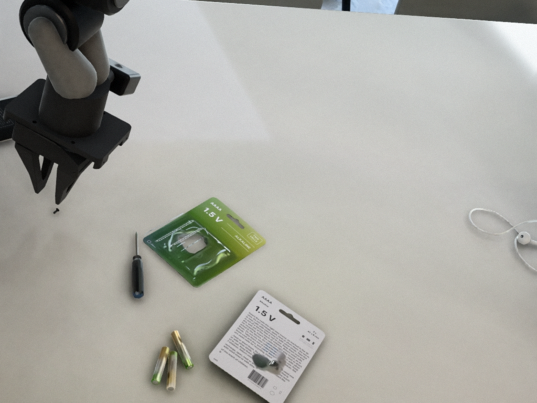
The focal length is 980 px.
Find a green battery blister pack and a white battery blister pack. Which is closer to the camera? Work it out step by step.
Green battery blister pack: at (251, 242), depth ~ 105.3 cm
White battery blister pack: at (242, 341), depth ~ 93.3 cm
Comparison: 93.3 < 105.3
Closer to the camera: white battery blister pack
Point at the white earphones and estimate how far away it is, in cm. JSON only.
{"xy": [522, 240], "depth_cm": 120.4}
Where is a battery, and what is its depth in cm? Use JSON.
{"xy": [159, 364], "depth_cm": 88.6}
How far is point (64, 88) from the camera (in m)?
0.844
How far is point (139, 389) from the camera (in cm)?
86.9
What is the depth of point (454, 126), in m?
1.364
